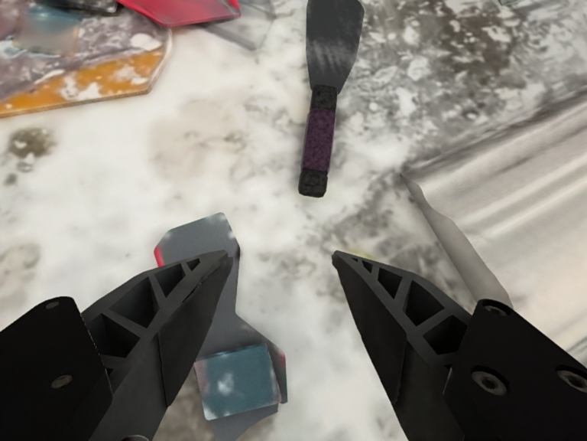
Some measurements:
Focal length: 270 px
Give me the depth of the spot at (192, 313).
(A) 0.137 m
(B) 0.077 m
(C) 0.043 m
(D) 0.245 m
B

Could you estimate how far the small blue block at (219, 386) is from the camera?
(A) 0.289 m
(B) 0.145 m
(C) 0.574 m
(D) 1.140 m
B

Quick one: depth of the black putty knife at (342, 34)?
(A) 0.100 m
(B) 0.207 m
B

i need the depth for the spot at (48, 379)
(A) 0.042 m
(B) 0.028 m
A

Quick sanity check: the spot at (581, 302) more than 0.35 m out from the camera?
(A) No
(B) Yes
A

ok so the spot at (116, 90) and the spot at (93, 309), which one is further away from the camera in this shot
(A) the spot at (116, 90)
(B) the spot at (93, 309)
A

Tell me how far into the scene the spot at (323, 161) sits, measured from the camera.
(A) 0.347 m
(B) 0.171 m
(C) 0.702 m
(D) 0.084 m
B

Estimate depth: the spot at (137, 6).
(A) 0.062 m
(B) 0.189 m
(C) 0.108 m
B

